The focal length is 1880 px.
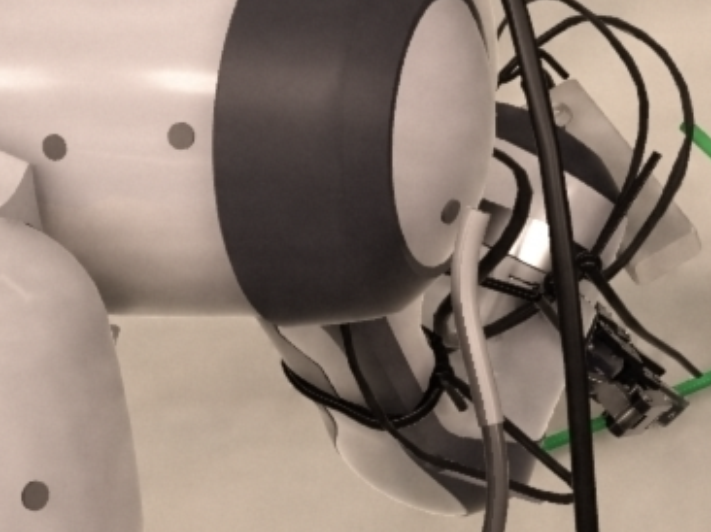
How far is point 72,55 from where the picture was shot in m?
0.441

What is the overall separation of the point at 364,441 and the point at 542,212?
0.415 ft

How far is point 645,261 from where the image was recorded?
938 mm

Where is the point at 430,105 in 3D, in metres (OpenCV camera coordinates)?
(0.017, -0.037, 0.438)

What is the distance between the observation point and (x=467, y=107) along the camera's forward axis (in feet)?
1.476

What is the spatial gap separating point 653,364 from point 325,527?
216 millimetres

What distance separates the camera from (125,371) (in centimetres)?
119.8

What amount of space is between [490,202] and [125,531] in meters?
0.414

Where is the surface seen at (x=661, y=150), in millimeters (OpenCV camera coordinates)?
(210, -79, 1281)

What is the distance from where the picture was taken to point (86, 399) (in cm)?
41.8

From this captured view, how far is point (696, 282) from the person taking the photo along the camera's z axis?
1.195 meters

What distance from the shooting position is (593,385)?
101.8 centimetres

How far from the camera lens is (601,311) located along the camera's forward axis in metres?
1.065

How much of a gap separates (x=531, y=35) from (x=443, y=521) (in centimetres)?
66.2

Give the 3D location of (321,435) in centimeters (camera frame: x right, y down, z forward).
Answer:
(-2.0, 10.3, 114.4)

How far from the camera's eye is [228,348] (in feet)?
3.941
